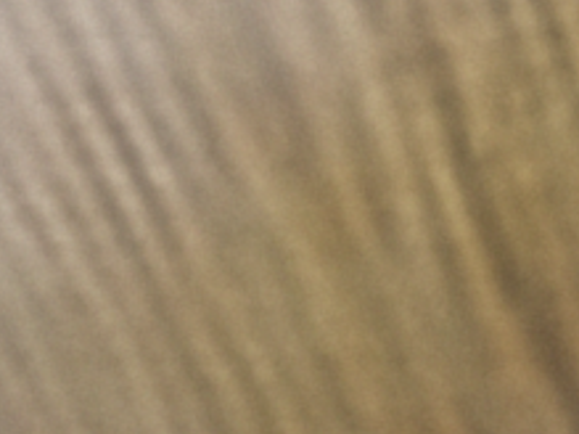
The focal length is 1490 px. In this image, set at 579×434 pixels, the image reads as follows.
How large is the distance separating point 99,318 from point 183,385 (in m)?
0.012

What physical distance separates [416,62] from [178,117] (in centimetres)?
2.5

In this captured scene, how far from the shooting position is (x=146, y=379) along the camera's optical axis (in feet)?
0.530

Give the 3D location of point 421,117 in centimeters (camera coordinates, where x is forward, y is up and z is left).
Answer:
(15.9, 1.0, -1.4)

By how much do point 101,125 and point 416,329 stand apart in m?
0.041

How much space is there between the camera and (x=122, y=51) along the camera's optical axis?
0.153m

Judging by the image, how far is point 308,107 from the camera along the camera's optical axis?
157 mm

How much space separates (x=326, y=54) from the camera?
0.511 ft

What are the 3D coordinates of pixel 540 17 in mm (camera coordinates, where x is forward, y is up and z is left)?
(158, 21, -26)

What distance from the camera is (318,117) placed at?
157 millimetres

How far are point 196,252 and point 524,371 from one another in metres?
0.039

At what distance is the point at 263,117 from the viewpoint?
0.156 metres

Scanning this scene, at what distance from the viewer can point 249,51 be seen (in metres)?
0.155

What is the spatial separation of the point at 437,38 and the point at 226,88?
2.2cm

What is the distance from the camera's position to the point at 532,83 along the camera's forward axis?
6.28 inches

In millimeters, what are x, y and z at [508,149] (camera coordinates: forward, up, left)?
(161, 7, -23)

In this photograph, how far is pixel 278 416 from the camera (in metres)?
0.164
